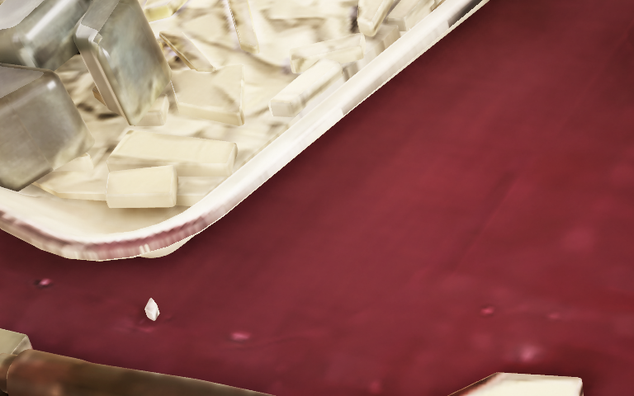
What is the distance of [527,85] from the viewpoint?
1.086ft

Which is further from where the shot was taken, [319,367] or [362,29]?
[362,29]

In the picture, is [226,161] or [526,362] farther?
[226,161]

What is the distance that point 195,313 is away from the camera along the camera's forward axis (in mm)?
293

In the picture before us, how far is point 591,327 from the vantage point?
26.7 centimetres

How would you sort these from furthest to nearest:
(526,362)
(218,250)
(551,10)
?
1. (551,10)
2. (218,250)
3. (526,362)

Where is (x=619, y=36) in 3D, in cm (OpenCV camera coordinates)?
(6.9, -3.7, 34.0)

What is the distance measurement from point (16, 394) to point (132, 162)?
0.066 metres

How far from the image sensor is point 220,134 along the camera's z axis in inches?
12.68

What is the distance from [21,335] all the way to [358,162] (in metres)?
0.083

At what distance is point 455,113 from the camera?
12.92 inches

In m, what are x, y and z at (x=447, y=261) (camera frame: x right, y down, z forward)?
(0.025, 0.012, 0.289)

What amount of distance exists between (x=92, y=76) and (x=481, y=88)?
86 mm

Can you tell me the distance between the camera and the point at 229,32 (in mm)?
349

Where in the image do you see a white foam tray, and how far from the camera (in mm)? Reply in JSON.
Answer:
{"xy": [108, 228], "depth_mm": 310}

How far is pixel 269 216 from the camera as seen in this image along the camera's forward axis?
1.027 ft

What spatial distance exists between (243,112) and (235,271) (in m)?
0.040

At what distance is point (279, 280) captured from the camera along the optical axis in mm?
296
